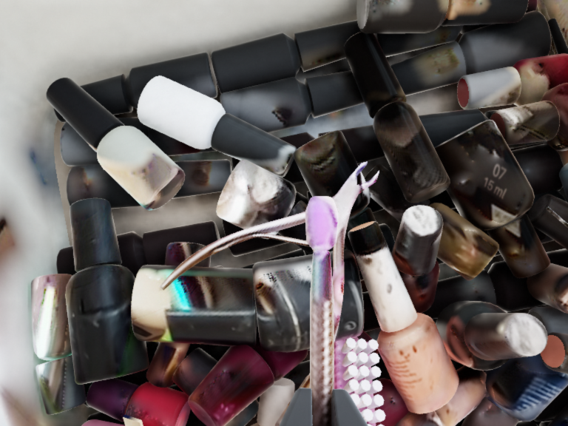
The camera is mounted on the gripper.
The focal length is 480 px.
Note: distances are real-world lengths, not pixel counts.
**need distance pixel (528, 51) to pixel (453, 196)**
approximately 82 mm

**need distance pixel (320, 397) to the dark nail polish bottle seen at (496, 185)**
approximately 138 mm

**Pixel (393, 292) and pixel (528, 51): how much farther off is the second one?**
approximately 35 mm

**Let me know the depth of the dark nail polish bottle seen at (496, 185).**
approximately 202 mm

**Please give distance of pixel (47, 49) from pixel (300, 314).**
approximately 163 mm

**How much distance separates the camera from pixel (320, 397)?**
approximately 104 mm

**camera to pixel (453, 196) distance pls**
approximately 212 mm

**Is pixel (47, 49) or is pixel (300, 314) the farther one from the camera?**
pixel (47, 49)

